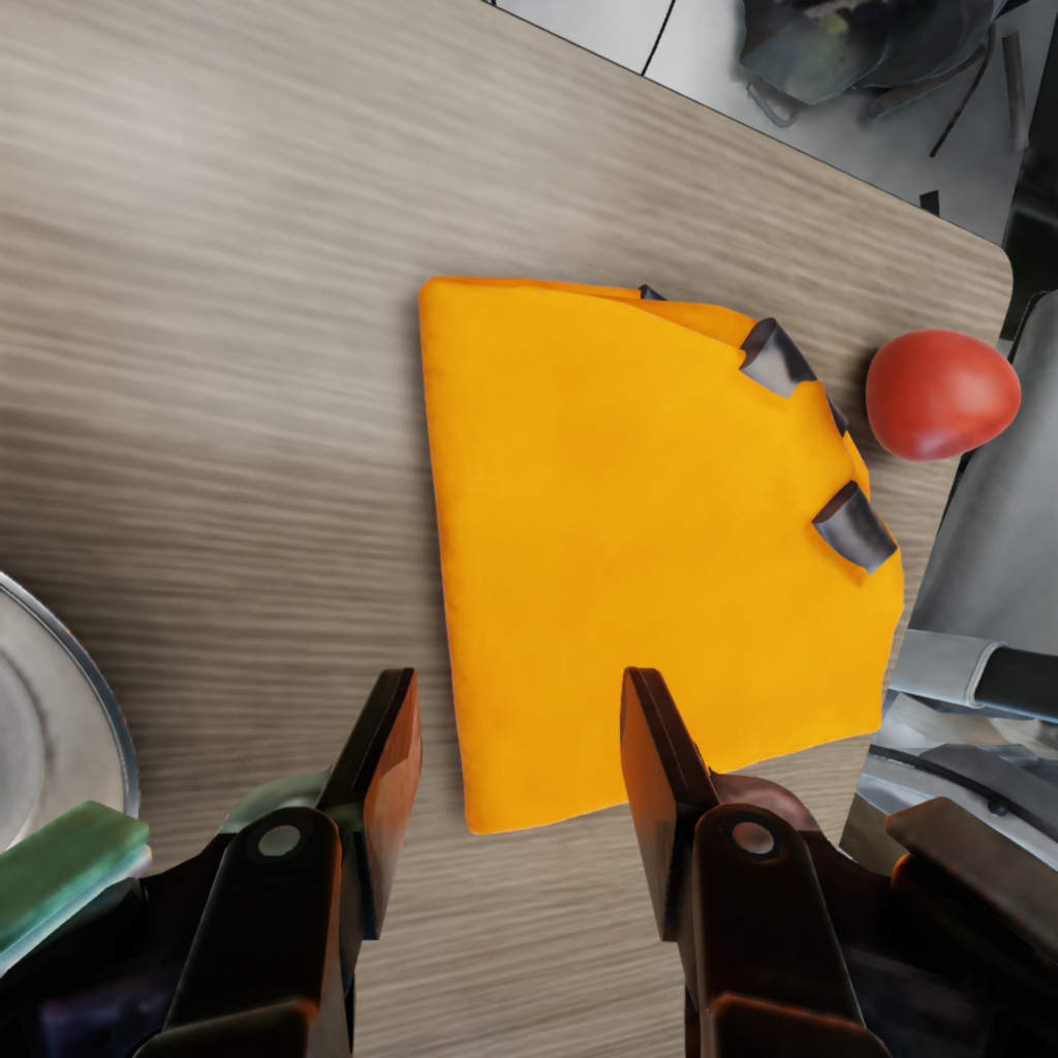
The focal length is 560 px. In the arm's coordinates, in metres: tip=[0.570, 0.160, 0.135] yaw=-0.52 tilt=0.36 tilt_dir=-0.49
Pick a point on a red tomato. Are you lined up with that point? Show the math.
Red tomato: at (953, 383)
Going straight down, the gripper lands at: (467, 624)
Error right in the image ≈ 0.140 m
Error up in the image ≈ 0.062 m
Image right, in the arm's axes = (cos(yaw), sin(yaw)) = (cos(-0.52), sin(-0.52)) = (0.868, -0.497)
Image up, in the arm's axes = (-sin(yaw), cos(yaw)) = (0.497, 0.868)
Move = error right × image right + error up × image up = 0.140 × (0.868, -0.497) + 0.062 × (0.497, 0.868) = (0.152, -0.016) m
Target = tip + move = (0.570, 0.160) + (0.152, -0.016) = (0.722, 0.144) m
Distance to move = √(0.152² + (-0.016)²) = 0.153 m
Lined up (within 0.02 m)? 0.153 ≥ 0.02, so no
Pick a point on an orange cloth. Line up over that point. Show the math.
Orange cloth: at (712, 458)
Going straight down, the gripper lands at: (467, 624)
Error right in the image ≈ 0.068 m
Error up in the image ≈ 0.041 m
Image right, in the arm's axes = (cos(yaw), sin(yaw)) = (cos(-0.52), sin(-0.52)) = (0.868, -0.497)
Image up, in the arm's axes = (-sin(yaw), cos(yaw)) = (0.497, 0.868)
Move = error right × image right + error up × image up = 0.068 × (0.868, -0.497) + 0.041 × (0.497, 0.868) = (0.079, 0.002) m
Target = tip + move = (0.570, 0.160) + (0.079, 0.002) = (0.649, 0.162) m
Distance to move = √(0.079² + 0.002²) = 0.079 m
Lined up before the move (within 0.02 m)? 0.079 ≥ 0.02, so no
